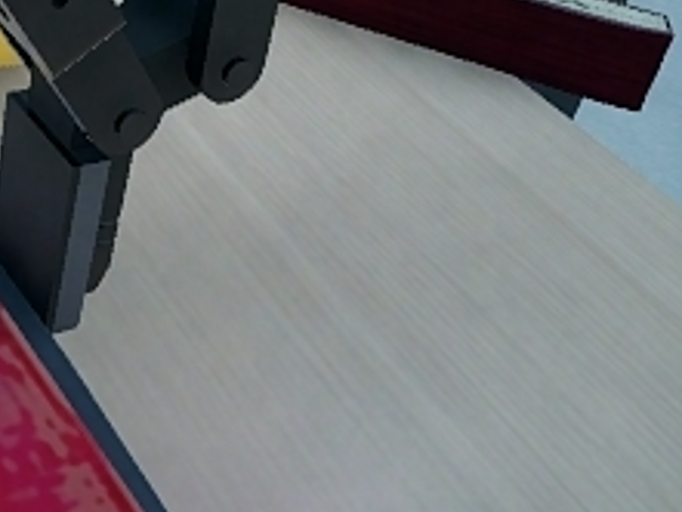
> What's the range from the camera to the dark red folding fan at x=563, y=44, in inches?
Around 16.7 inches.
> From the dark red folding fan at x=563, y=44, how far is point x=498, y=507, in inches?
Around 8.9 inches.
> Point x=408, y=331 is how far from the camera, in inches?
Around 11.3 inches.
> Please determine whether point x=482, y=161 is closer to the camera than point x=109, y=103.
No.
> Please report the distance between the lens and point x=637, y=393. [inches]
Around 11.6 inches.
